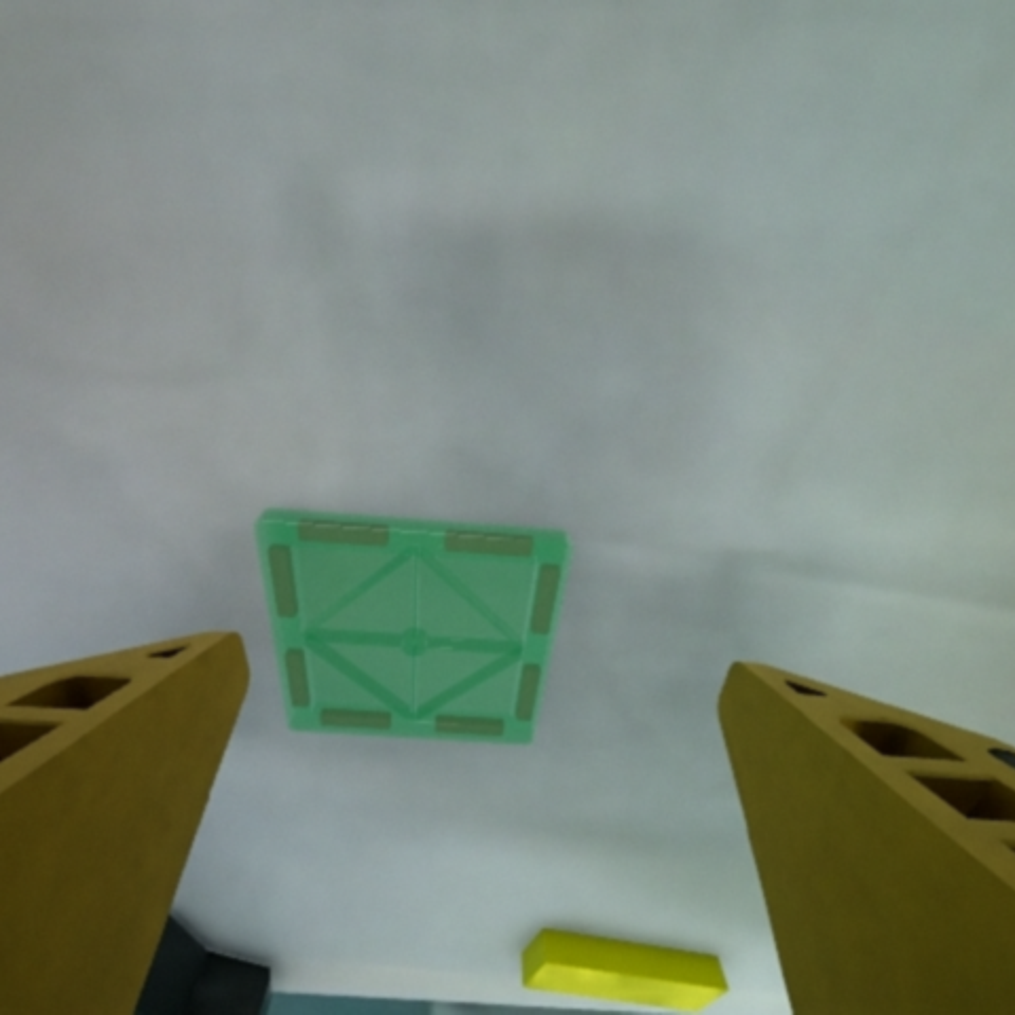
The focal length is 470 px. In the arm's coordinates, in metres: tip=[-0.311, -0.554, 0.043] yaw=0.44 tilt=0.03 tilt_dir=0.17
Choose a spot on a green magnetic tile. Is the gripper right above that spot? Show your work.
Green magnetic tile: pixel (438, 635)
Going straight down, the gripper lands at: (484, 585)
Gap right in the image ≈ -0.011 m
Gap up in the image ≈ -0.017 m
Image right, in the arm's axes = (cos(yaw), sin(yaw)) = (cos(0.44), sin(0.44)) = (0.905, 0.426)
Image up, in the arm's axes = (-sin(yaw), cos(yaw)) = (-0.426, 0.905)
Move = gap right × image right + gap up × image up = -0.011 × (0.905, 0.426) + (-0.017) × (-0.426, 0.905) = (-0.003, -0.020) m
New position = tip + move = (-0.311, -0.554) + (-0.003, -0.020) = (-0.314, -0.574) m
Length of the move = √((-0.003)² + (-0.020)²) = 0.02022 m
Lined up (within 0.02 m)? 0.02022 ≥ 0.02, so no
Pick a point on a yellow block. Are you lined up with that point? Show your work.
Yellow block: pixel (656, 965)
Going straight down, the gripper lands at: (484, 585)
Gap right in the image ≈ 0.089 m
Gap up in the image ≈ -0.214 m
Image right, in the arm's axes = (cos(yaw), sin(yaw)) = (cos(0.44), sin(0.44)) = (0.905, 0.426)
Image up, in the arm's axes = (-sin(yaw), cos(yaw)) = (-0.426, 0.905)
Move = gap right × image right + gap up × image up = 0.089 × (0.905, 0.426) + (-0.214) × (-0.426, 0.905) = (0.172, -0.156) m
New position = tip + move = (-0.311, -0.554) + (0.172, -0.156) = (-0.139, -0.710) m
Length of the move = √(0.172² + (-0.156)²) = 0.232 m
Lined up (within 0.02 m)? 0.232 ≥ 0.02, so no
